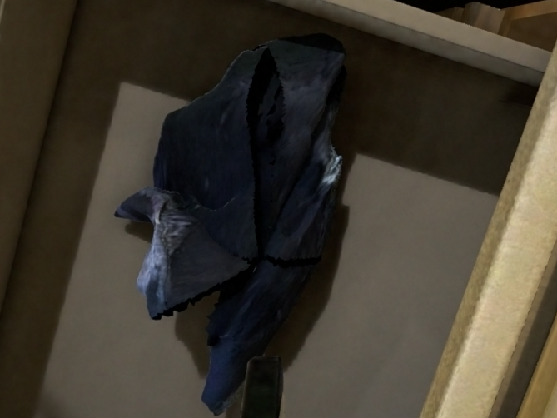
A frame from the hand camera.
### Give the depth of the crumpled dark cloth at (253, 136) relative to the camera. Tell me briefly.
The crumpled dark cloth at (253, 136) lies at roughly 32 cm from the camera.

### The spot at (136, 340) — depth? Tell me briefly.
The spot at (136, 340) has a depth from the camera of 40 cm.

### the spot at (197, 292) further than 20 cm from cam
yes

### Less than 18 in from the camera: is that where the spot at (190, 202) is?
yes

